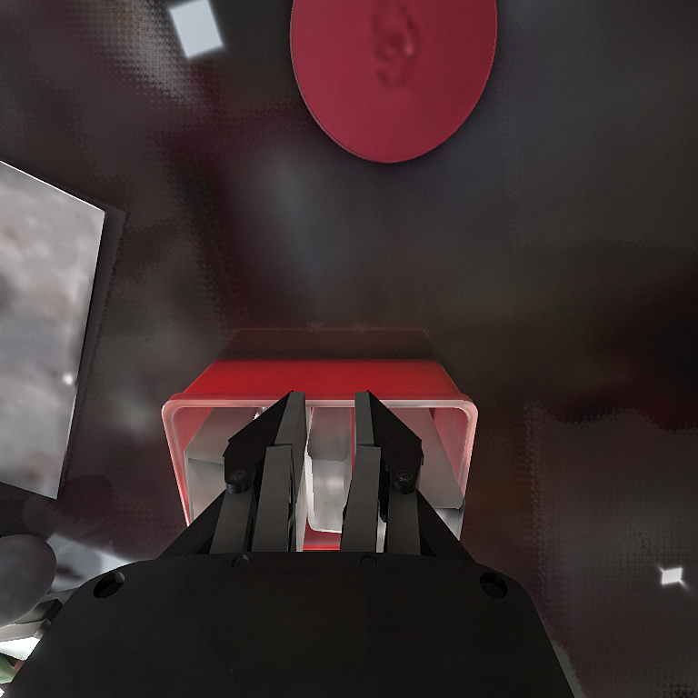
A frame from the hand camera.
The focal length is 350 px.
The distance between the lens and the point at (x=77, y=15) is 15.2cm.
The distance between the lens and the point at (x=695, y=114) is 16.6cm.
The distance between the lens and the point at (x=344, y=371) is 19.3cm.
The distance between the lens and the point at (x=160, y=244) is 18.8cm.
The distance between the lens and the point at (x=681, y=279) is 19.5cm.
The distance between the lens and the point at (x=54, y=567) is 24.8cm.
